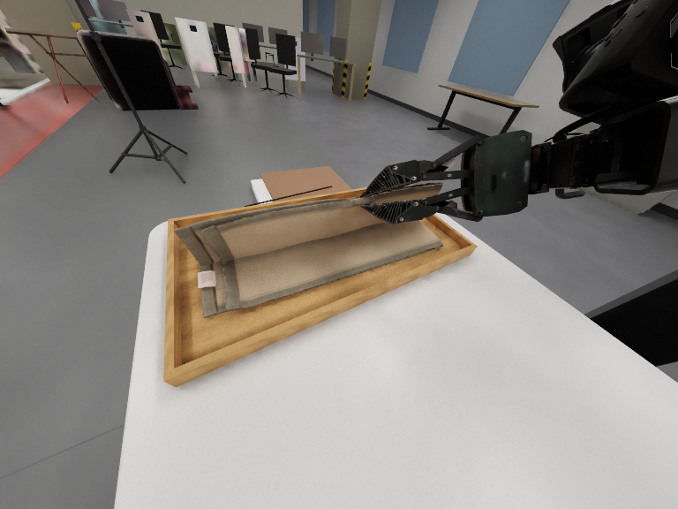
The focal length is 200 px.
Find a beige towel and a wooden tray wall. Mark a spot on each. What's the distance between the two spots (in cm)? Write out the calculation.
Beige towel: pixel (274, 254), depth ~ 31.5 cm
Wooden tray wall: pixel (173, 319), depth ~ 22.2 cm
Gap across the image ~ 10.8 cm
Depth gap = 31.5 - 22.2 = 9.3 cm
Total distance = sqrt(gap across the image**2 + depth gap**2) = sqrt(10.8**2 + 9.3**2) = 14.3 cm
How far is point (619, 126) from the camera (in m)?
0.134
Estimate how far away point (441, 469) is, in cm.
18.3
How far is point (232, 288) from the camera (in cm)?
26.1
